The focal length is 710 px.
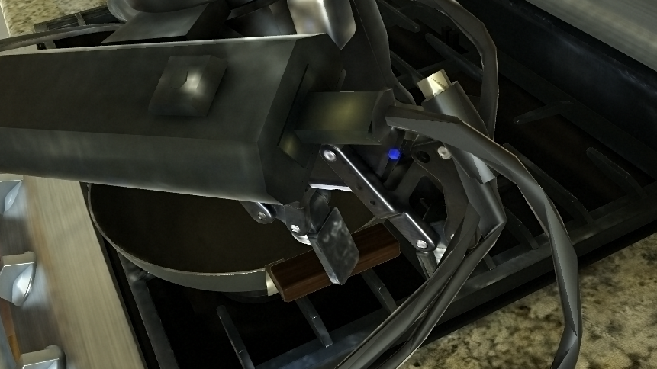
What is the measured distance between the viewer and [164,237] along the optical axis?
607 mm

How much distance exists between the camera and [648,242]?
0.603m

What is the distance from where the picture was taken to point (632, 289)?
565 millimetres

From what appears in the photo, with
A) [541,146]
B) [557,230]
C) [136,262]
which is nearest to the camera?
[557,230]

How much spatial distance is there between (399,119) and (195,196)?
52.2cm

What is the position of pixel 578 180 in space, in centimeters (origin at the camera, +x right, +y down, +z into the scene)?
(25.4, -0.4, 71.5)

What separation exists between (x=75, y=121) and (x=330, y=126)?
0.079m

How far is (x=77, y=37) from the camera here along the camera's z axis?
1.041 metres

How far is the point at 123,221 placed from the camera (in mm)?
596

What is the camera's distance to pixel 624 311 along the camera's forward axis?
1.803 feet

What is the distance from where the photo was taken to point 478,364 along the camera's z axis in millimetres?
527

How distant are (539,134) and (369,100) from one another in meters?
0.651

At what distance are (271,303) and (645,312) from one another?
0.304 metres

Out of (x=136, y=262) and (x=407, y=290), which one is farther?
(x=407, y=290)

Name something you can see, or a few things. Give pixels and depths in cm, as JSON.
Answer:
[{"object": "stove knob", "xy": [15, 276], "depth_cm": 63.9}]

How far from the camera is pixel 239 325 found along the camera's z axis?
2.001 ft

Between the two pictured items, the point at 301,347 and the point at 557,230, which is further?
the point at 301,347

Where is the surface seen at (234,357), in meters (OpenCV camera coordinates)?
(-0.078, 0.144, 0.590)
